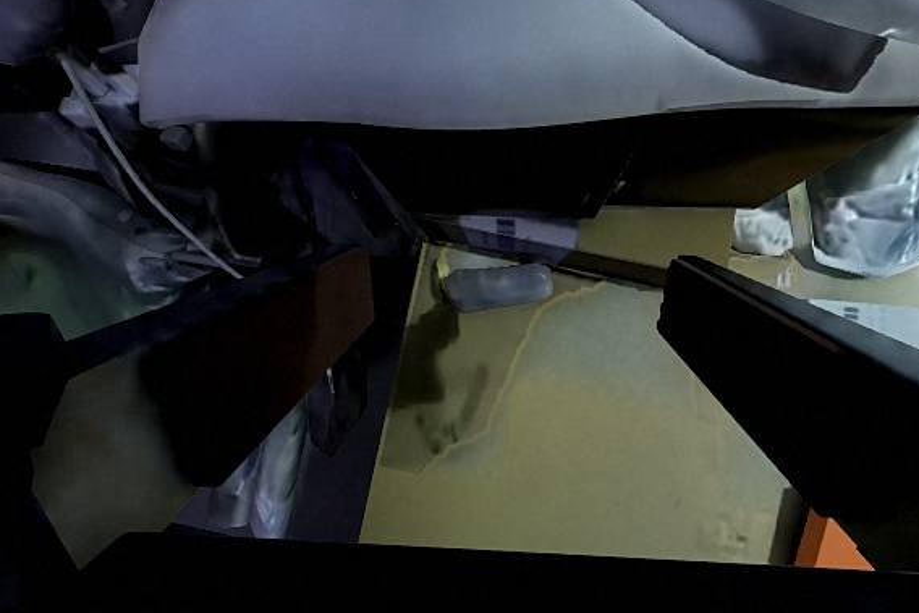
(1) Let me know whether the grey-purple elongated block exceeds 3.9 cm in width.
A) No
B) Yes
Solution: A) No
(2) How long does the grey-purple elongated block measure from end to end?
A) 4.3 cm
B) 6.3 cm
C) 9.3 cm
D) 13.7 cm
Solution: B) 6.3 cm
